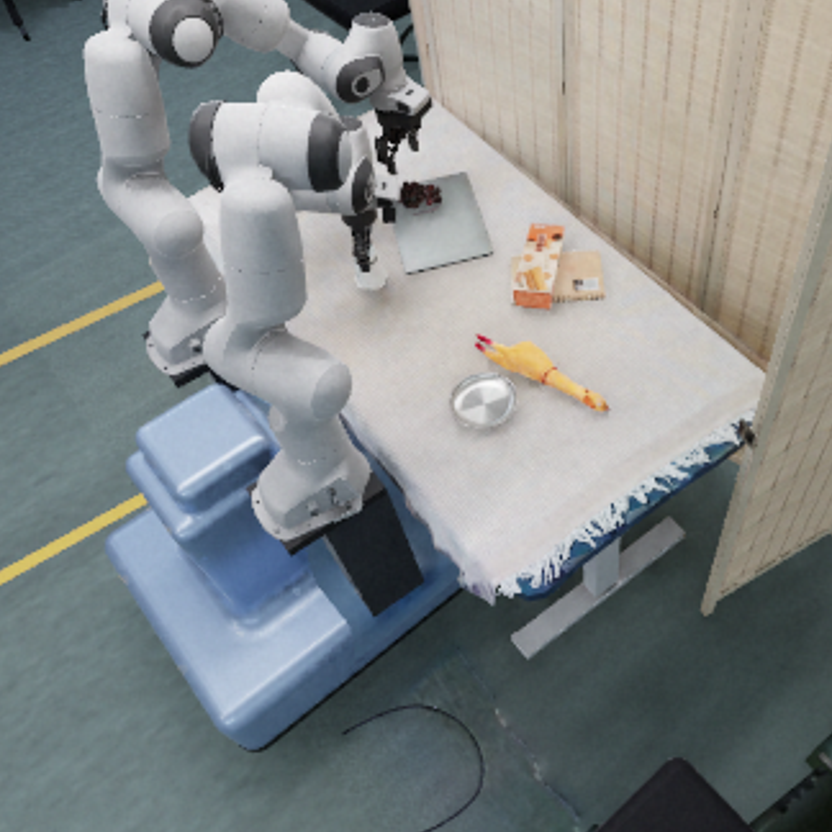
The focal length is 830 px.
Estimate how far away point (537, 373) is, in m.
1.657
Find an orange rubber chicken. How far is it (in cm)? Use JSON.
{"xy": [514, 360], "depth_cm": 166.8}
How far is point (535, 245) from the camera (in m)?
1.828
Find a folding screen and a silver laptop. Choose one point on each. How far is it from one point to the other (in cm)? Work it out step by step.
Folding screen: pixel (740, 65), depth ≈ 148.6 cm
Silver laptop: pixel (466, 234), depth ≈ 192.1 cm
Difference across the image ≈ 56.4 cm
Depth difference = 192.1 - 148.6 = 43.5 cm
Distance = sqrt(difference across the image^2 + depth difference^2) = sqrt(56.4^2 + 43.5^2) = 71.2 cm
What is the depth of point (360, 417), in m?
1.670
